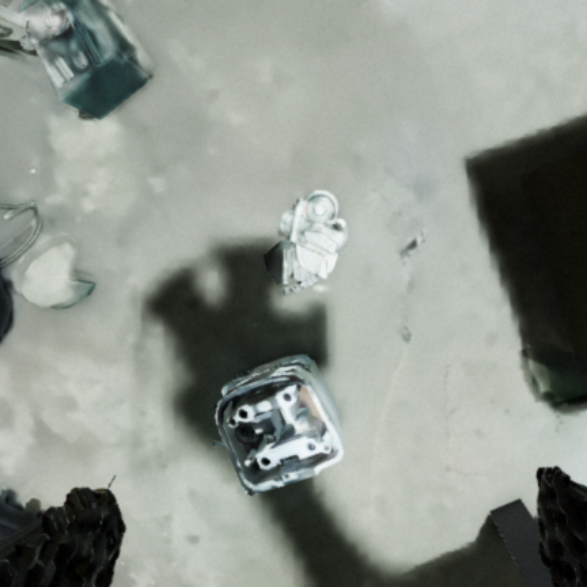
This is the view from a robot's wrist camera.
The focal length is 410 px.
Lining up the fingers on the point at 337,181 means moving them 2 centimetres to the right and 6 centimetres up.
Depth-wise, along the approach, the point at 337,181 lies in front of the fingers by 42 centimetres.
